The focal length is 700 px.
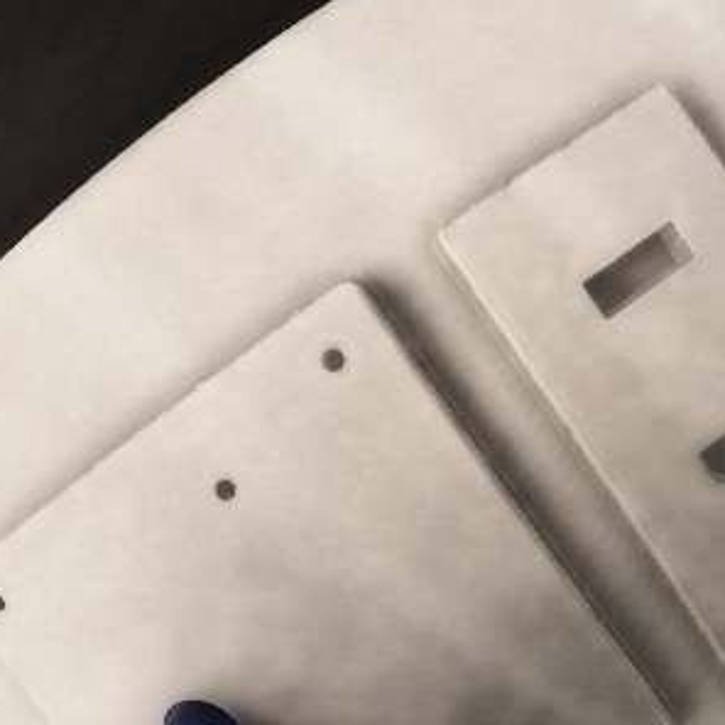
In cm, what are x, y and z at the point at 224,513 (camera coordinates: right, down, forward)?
(-2.5, 2.7, 12.1)

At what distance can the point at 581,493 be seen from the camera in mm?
120

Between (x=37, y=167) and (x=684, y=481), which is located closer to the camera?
(x=684, y=481)

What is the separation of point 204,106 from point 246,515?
0.076 m

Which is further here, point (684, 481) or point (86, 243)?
point (86, 243)

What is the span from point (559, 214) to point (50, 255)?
0.325 ft

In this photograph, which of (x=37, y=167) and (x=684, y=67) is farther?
(x=37, y=167)

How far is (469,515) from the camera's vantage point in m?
0.115

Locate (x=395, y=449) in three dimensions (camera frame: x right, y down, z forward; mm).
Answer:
(5, 15, 116)

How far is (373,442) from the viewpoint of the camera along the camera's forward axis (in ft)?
0.383

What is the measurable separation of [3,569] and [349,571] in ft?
0.241

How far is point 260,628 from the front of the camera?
0.121 metres

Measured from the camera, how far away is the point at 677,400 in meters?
0.109

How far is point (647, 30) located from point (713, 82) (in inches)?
0.64

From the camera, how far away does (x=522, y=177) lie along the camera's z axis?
0.111m

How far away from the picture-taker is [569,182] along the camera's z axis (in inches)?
4.34

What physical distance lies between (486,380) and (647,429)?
0.030m

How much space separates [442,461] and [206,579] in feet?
0.159

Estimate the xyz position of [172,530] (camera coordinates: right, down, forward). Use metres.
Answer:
(-0.035, 0.030, 0.122)

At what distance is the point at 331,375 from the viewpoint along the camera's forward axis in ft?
0.384

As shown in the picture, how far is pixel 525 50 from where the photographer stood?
0.386 feet
